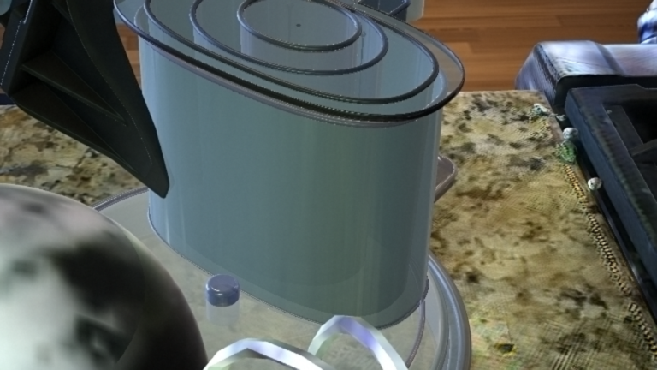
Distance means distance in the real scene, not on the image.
> need distance the spot at pixel [199, 353] to the spot at pixel [638, 227]
Roughly is fine.
40 cm
> Please tell me the depth of the spot at pixel [399, 363] as seen from the camera. Roughly is fine.
9 cm
> Compare the spot at pixel [290, 350] with the spot at pixel [94, 128]: which one is closer to the camera?
the spot at pixel [290, 350]
> what depth is the spot at pixel [638, 227] at
Roughly is fine.
55 cm
